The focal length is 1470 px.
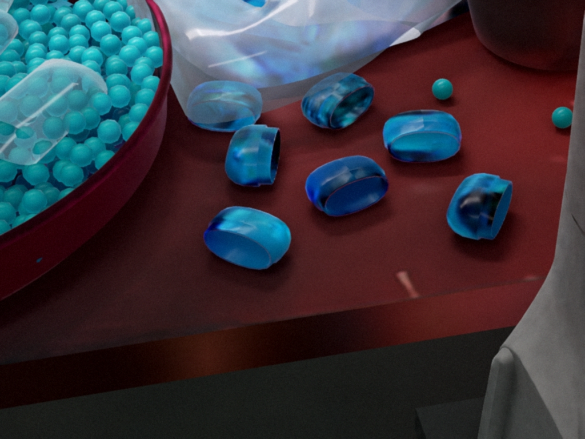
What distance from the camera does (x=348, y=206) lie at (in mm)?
666

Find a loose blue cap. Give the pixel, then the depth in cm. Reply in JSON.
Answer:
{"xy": [416, 137], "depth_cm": 70.3}

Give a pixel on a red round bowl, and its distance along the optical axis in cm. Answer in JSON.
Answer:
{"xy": [103, 203], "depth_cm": 62.3}

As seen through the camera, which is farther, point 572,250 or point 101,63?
point 101,63

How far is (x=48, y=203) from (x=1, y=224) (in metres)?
0.027

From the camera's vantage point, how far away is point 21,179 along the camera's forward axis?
2.172 feet

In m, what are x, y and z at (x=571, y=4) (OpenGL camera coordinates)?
(0.135, 0.104, -0.712)

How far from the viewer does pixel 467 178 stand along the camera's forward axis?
65.5 cm

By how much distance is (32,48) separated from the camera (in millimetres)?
701

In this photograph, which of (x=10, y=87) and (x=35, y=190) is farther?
(x=10, y=87)

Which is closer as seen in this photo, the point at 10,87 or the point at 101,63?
the point at 10,87

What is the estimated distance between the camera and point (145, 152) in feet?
2.132

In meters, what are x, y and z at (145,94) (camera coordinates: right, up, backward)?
(-0.066, 0.056, -0.658)

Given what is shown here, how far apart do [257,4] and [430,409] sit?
262 millimetres

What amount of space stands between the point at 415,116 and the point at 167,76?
117 millimetres

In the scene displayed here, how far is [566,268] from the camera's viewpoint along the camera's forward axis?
0.447 m

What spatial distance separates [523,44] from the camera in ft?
2.415

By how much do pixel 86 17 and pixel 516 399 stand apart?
346mm

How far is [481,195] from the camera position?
2.103ft
